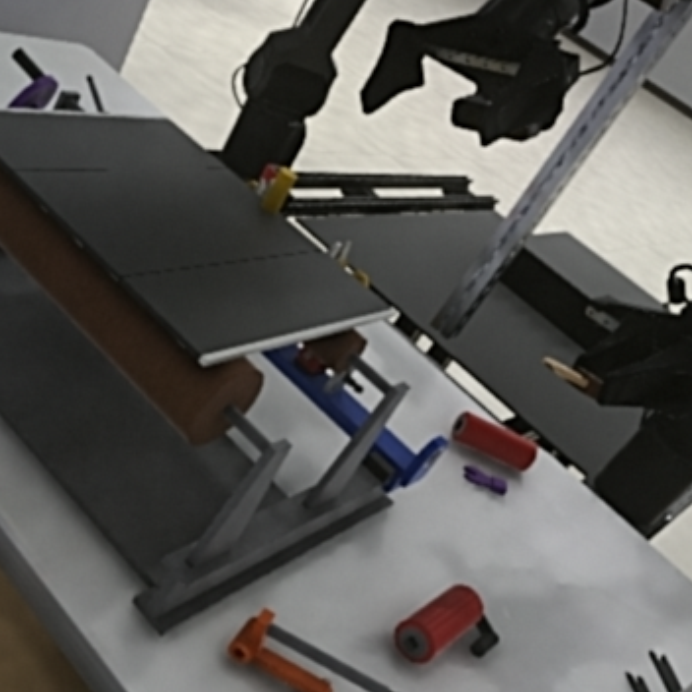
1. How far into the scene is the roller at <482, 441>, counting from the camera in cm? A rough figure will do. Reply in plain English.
The range from the camera to the roller at <482, 441> is 90cm.
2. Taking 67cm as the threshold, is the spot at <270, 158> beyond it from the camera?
yes
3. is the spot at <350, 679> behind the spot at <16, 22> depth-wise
no
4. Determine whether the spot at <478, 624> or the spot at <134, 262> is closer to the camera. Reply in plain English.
Measured from the camera, the closer of the spot at <478, 624> and the spot at <134, 262> is the spot at <134, 262>.
